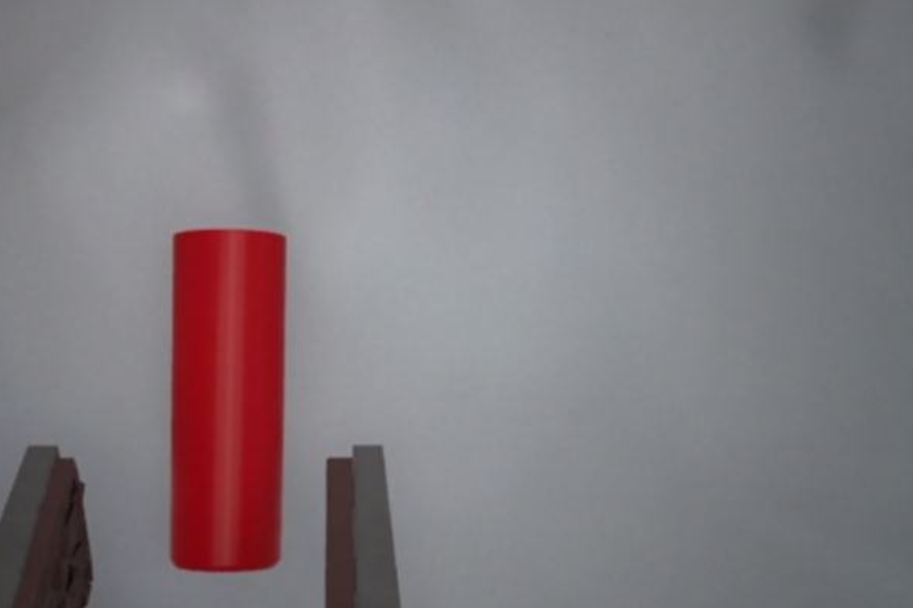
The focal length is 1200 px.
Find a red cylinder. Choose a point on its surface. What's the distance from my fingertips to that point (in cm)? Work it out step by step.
Where the fingertips would meet: at (209, 513), depth ≈ 14.4 cm
Red cylinder: at (210, 484), depth ≈ 15.3 cm
Ahead = object depth - fingertip depth = 15.3 - 14.4 = 0.9 cm
Right of the fingertips ≈ -0.1 cm
Down from the fingertips ≈ -0.2 cm
Distance = √(ahead² + right² + down²) = √(0.9² + (-0.1)² + (-0.2)²) = 0.9 cm
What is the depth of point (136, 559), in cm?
16.6
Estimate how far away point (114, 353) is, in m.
0.168
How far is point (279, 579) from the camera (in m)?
0.166
